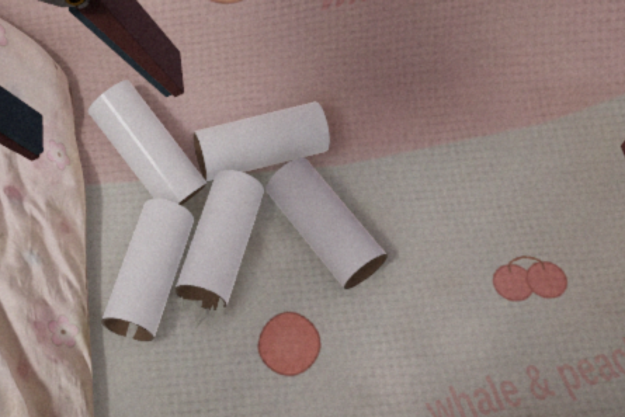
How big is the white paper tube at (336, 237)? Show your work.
Real size ≈ 10.9 cm
Edges: (279, 168), (369, 276)
Apparent size = √((369 − 279)² + (276 − 168)²) = 141 px
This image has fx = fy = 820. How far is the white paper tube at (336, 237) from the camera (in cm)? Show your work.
Distance from the camera = focal length × real size ÷ apparent size = 820 × 10.9 ÷ 141 = 63.4 cm
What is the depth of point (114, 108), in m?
0.621
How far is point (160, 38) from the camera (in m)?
0.305
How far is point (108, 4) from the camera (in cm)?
26.9
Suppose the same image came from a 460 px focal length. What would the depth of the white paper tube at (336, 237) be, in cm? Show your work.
Distance from the camera = focal length × real size ÷ apparent size = 460 × 10.9 ÷ 141 = 35.6 cm
